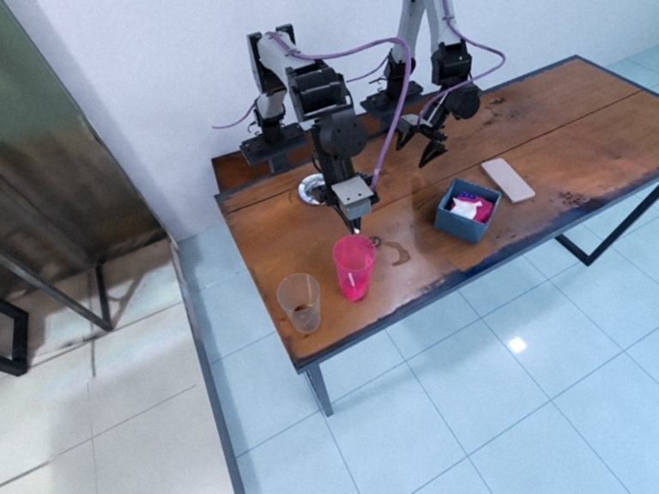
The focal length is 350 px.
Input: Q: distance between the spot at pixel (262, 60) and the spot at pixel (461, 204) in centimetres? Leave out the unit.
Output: 55.2
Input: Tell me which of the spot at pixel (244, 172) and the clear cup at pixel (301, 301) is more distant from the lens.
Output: spot at pixel (244, 172)
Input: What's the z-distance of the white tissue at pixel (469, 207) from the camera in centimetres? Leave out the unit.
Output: 83.4
